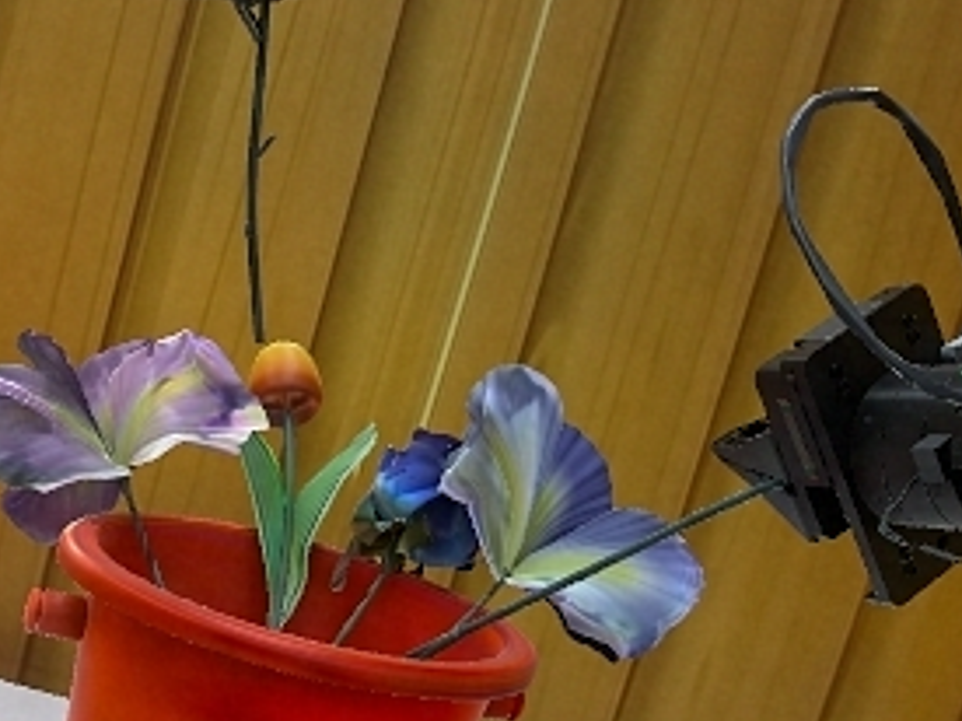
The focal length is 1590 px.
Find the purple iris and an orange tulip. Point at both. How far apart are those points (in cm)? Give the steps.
Purple iris: at (1, 418), depth ≈ 65.5 cm
Orange tulip: at (295, 376), depth ≈ 76.1 cm
Difference across the image ≈ 11.6 cm
Depth difference = 76.1 - 65.5 = 10.6 cm
Straight-line distance = √(difference across the image² + depth difference²) = √(11.6² + 10.6²) = 15.7 cm
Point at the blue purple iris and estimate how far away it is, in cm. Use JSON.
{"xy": [522, 442], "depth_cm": 69.5}
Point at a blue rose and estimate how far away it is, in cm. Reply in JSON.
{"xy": [411, 505], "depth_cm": 71.2}
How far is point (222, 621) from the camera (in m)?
0.558
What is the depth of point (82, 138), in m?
0.900
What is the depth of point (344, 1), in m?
0.885
